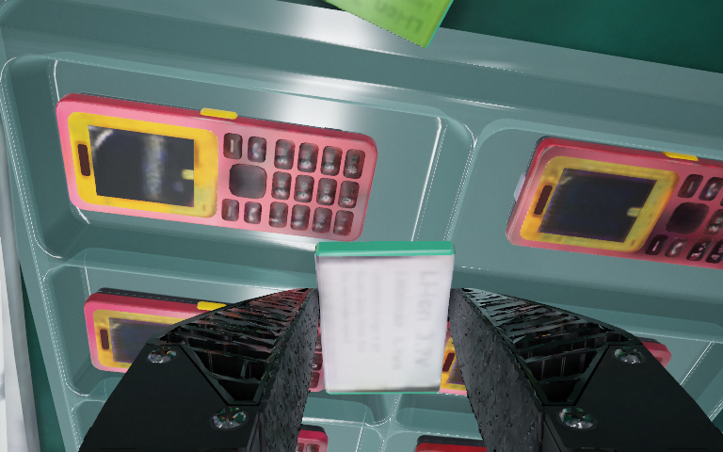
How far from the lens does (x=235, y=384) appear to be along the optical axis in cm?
9.5

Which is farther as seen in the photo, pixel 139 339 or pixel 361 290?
pixel 139 339

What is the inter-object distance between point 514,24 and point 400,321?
0.390ft

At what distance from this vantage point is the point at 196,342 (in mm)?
110

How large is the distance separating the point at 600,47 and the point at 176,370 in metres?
0.19

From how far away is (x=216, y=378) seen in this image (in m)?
0.10

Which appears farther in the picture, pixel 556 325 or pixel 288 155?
pixel 288 155

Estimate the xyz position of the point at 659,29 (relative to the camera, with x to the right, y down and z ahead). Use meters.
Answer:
(0.107, -0.071, 0.208)

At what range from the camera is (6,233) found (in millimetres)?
251

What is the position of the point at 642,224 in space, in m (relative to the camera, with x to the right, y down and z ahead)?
(0.116, -0.001, 0.240)

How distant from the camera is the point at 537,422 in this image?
8.8cm

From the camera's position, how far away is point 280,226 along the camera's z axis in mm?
241

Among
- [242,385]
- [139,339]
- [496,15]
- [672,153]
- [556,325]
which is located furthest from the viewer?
[139,339]

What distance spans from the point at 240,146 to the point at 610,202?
5.83 inches

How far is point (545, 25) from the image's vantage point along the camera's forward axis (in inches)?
8.16

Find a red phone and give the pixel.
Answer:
(320,200)

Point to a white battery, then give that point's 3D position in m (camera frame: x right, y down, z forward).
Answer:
[373,350], at (0.003, 0.035, 0.163)

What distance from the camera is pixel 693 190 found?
23.0 cm
